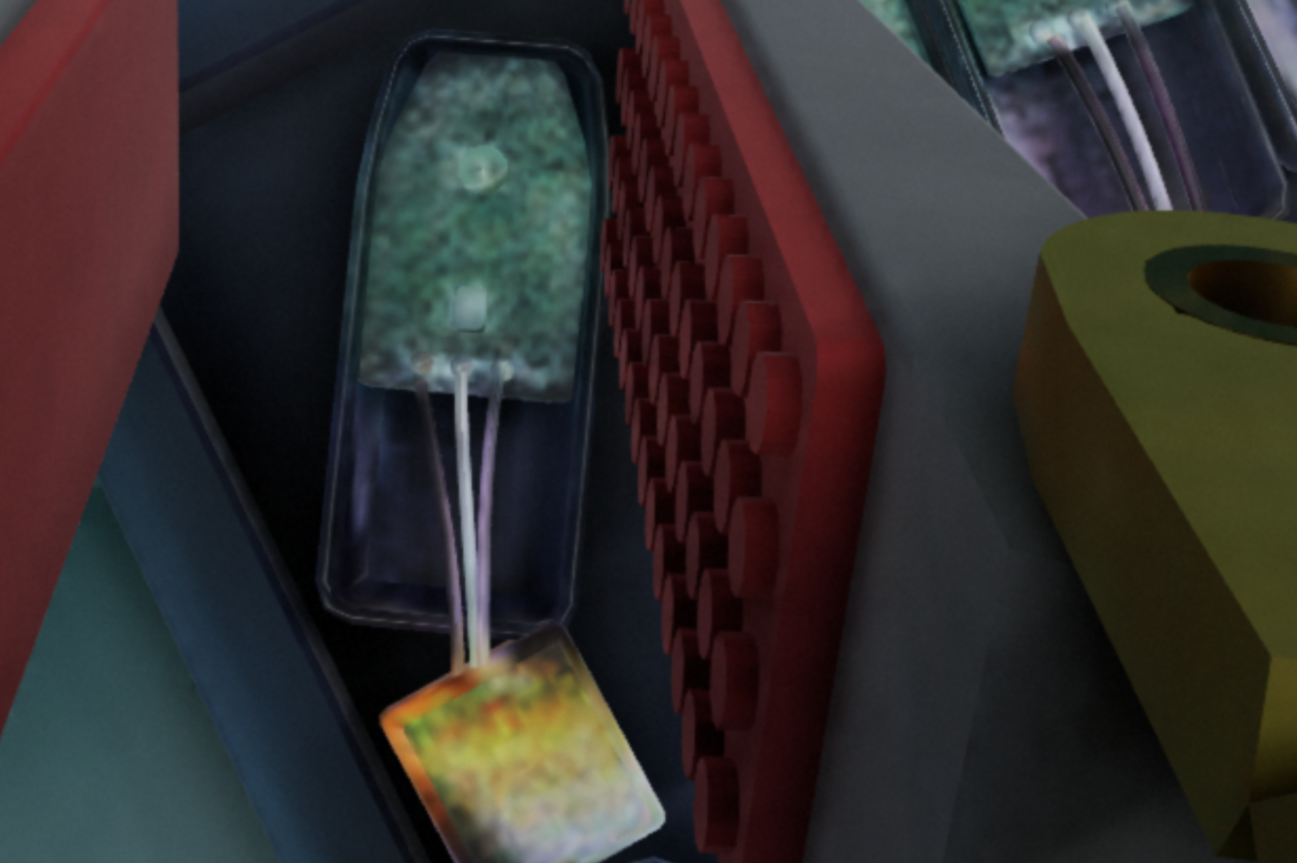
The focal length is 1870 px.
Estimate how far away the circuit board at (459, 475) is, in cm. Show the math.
True size: about 2.0 cm
Edges: (324, 486), (589, 465)
Size in pixels = sqrt((589 - 324)^2 + (486 - 465)^2) = 266 px
Distance = focal length * true size / size in pixels = 1870 * 2.0 / 266 = 14.1 cm
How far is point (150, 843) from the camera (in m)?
0.157
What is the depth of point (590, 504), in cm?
15.4
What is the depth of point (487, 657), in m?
0.138
